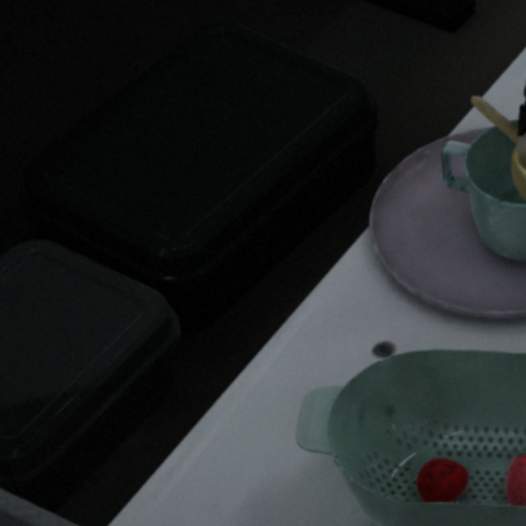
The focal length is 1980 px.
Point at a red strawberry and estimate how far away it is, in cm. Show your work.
Location: (452, 484)
Opposite edges: (417, 479), (468, 479)
Span in the image = 468 - 417 = 51 px
Actual span ≈ 4.5 cm
Depth = focal length · actual span / span in the image = 1980 · 4.5 / 51 = 174.7 cm
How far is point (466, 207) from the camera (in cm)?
200.9
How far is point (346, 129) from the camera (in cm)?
278.2
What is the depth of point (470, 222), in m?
1.993
